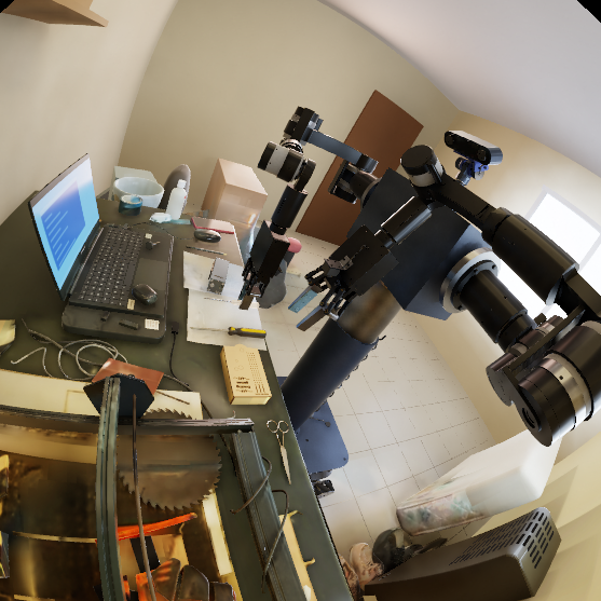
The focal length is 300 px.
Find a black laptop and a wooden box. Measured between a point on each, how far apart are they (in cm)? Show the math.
Black laptop: at (95, 283), depth ≈ 57.1 cm
Wooden box: at (253, 384), depth ≈ 59.7 cm
Gap across the image ≈ 43.3 cm
Depth gap = 59.7 - 57.1 = 2.6 cm
Total distance = sqrt(gap across the image^2 + depth gap^2) = sqrt(43.3^2 + 2.6^2) = 43.4 cm
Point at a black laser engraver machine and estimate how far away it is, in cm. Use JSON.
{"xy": [125, 413], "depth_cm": 39.2}
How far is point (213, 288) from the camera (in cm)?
78.0
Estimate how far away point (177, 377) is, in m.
0.558
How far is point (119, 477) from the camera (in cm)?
34.7
